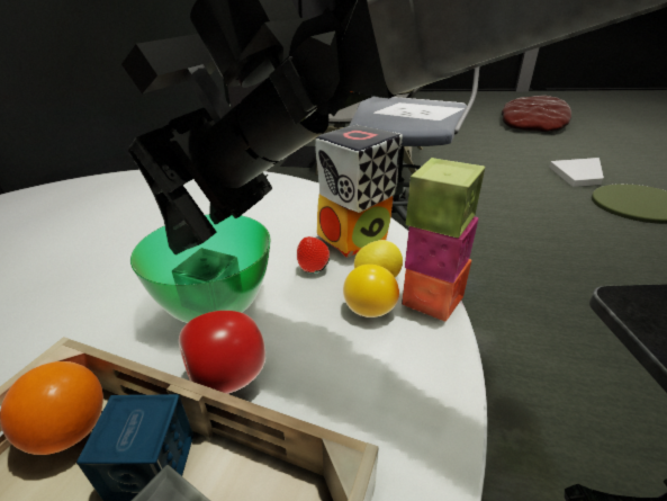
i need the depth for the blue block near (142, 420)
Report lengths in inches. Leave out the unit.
10.6
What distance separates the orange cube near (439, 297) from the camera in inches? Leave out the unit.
17.2
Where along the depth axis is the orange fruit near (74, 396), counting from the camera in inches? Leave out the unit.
11.1
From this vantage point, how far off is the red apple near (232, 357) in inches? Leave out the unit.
12.5
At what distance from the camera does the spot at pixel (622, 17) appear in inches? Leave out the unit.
7.4
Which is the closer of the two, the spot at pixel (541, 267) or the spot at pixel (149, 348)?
spot at pixel (149, 348)
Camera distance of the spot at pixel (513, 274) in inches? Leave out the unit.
69.9
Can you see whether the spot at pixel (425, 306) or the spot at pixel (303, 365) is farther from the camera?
spot at pixel (425, 306)
